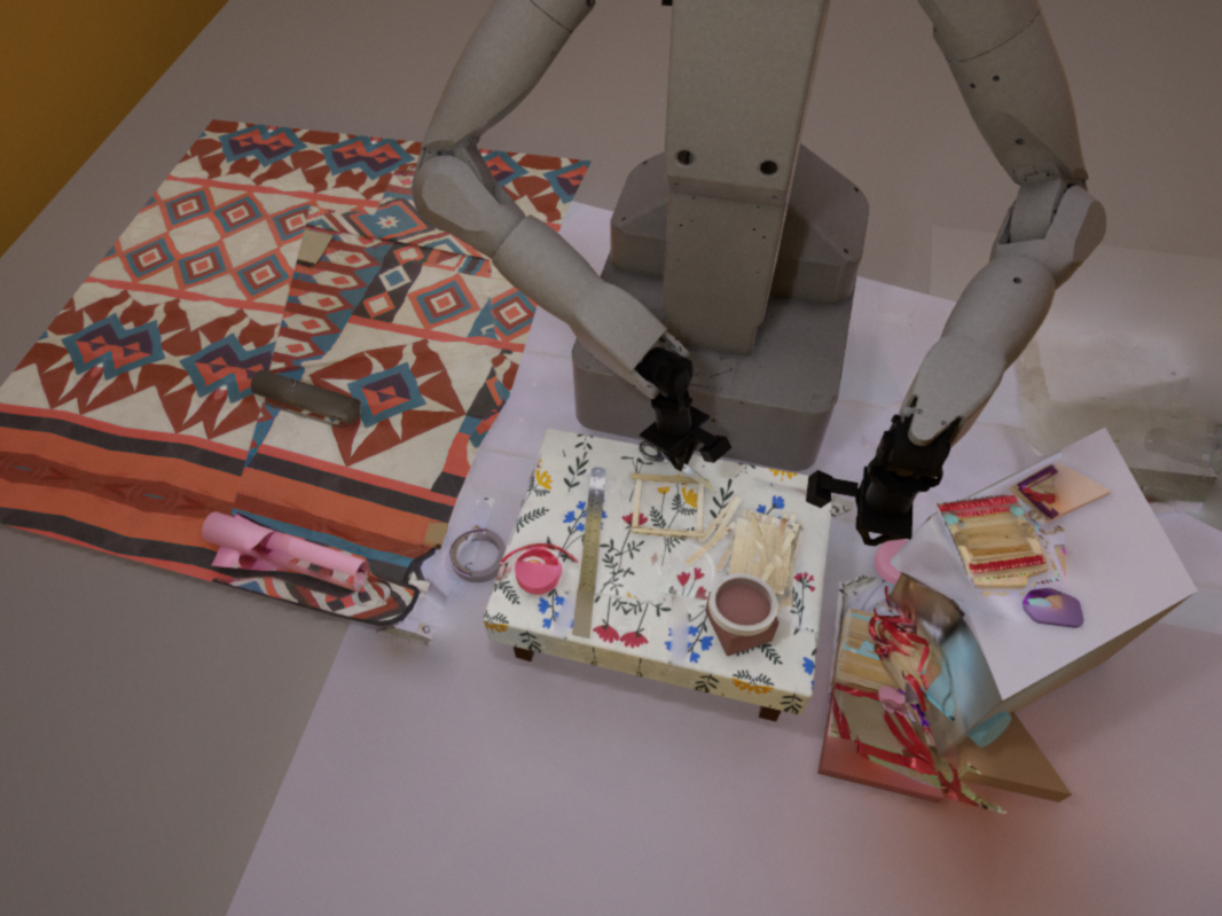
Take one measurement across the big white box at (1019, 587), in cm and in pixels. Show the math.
Real size ~ 39.2 cm
Opposite edges: (927, 639), (1153, 512)
Size in the image = sqrt((1153 - 927)**2 + (639 - 512)**2) = 259 px
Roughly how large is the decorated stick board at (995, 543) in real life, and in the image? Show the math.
Real size ~ 15.3 cm
Opposite edges: (974, 497), (1017, 589)
Size in the image = sqrt((1017 - 974)**2 + (589 - 497)**2) = 102 px
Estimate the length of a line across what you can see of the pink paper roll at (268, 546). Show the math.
Real size ~ 34.6 cm
Opposite edges: (201, 534), (368, 564)
Size in the image = sqrt((368 - 201)**2 + (564 - 534)**2) = 170 px
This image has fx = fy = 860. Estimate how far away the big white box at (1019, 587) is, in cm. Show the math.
Depth = focal length * real size / size in the image = 860 * 39.2 / 259 = 130.2 cm
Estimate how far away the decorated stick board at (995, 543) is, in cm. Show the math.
Depth = focal length * real size / size in the image = 860 * 15.3 / 102 = 129.0 cm
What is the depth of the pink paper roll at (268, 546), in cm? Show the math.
Depth = focal length * real size / size in the image = 860 * 34.6 / 170 = 175.0 cm
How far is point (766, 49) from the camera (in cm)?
108.5
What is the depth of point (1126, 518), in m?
1.339
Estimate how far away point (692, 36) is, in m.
1.099
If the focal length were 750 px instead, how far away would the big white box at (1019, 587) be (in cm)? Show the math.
Depth = focal length * real size / size in the image = 750 * 39.2 / 259 = 113.5 cm
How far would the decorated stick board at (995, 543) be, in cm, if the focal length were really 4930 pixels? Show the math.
Depth = focal length * real size / size in the image = 4930 * 15.3 / 102 = 739.5 cm
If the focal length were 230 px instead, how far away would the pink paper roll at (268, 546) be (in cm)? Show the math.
Depth = focal length * real size / size in the image = 230 * 34.6 / 170 = 46.8 cm
